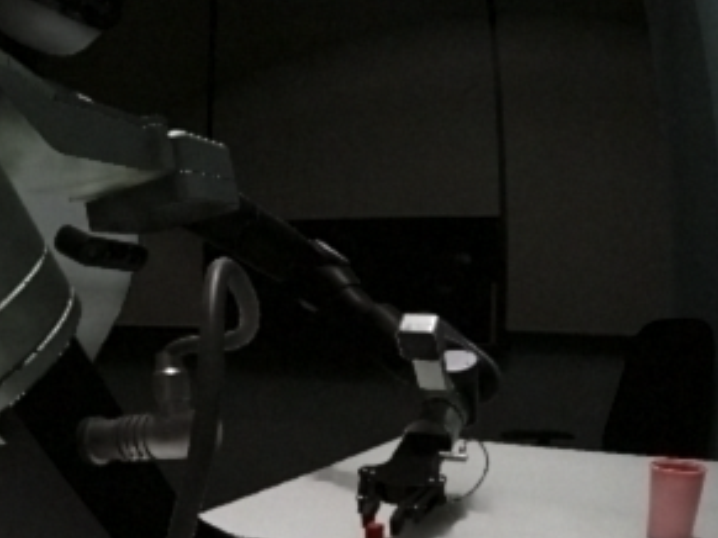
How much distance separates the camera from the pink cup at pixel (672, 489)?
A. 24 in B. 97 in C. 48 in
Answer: A. 24 in
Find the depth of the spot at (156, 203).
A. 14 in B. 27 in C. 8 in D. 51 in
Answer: C. 8 in
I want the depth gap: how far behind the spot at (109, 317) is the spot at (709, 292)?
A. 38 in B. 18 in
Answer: A. 38 in
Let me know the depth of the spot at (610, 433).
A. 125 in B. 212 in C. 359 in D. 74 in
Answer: D. 74 in
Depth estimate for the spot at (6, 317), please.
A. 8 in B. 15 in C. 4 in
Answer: C. 4 in
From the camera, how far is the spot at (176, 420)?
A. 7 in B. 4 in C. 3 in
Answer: B. 4 in
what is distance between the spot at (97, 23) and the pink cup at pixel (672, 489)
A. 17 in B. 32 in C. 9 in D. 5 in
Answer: B. 32 in
